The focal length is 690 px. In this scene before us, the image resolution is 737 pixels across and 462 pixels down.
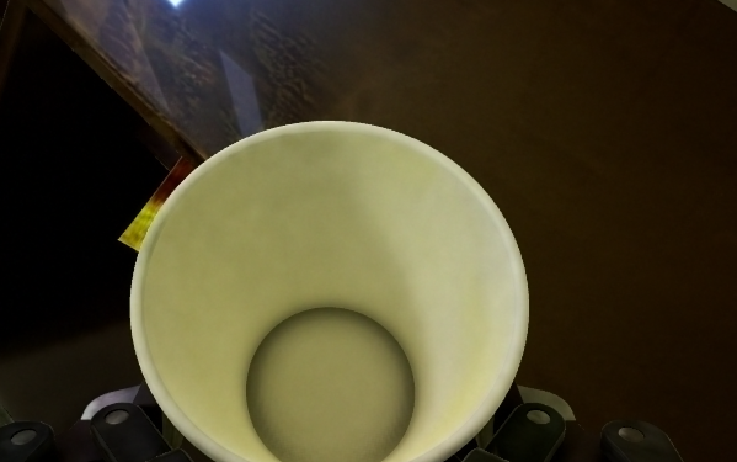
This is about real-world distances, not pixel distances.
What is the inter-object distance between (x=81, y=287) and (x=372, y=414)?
41.9 cm

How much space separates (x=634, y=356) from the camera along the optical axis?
0.992ft

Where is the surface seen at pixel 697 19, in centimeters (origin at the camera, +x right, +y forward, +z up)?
(17.8, 38.4, 11.5)

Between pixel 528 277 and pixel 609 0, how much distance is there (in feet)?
0.577

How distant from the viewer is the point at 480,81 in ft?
1.193

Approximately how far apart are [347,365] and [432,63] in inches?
7.35

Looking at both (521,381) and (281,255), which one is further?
(521,381)

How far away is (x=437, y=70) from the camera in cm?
36.6

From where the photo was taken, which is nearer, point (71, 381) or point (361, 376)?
point (361, 376)

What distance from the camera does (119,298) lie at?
575 mm

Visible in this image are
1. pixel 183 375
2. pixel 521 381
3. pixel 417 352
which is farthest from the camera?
pixel 521 381

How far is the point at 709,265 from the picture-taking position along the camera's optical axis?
322mm

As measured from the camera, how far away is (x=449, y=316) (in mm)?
202

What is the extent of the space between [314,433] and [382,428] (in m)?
0.024

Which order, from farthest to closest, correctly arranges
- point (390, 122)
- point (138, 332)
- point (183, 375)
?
point (390, 122), point (183, 375), point (138, 332)

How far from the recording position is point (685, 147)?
1.144ft

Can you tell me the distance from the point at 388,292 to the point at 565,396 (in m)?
0.109

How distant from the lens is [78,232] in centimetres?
56.6

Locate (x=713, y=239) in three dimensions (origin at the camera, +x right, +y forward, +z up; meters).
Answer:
(0.160, 0.327, -0.004)

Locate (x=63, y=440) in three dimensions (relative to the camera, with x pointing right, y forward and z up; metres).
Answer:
(-0.068, 0.149, -0.047)

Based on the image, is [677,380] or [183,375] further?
[677,380]

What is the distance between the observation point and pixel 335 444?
23.7 centimetres

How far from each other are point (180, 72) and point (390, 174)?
0.221 metres
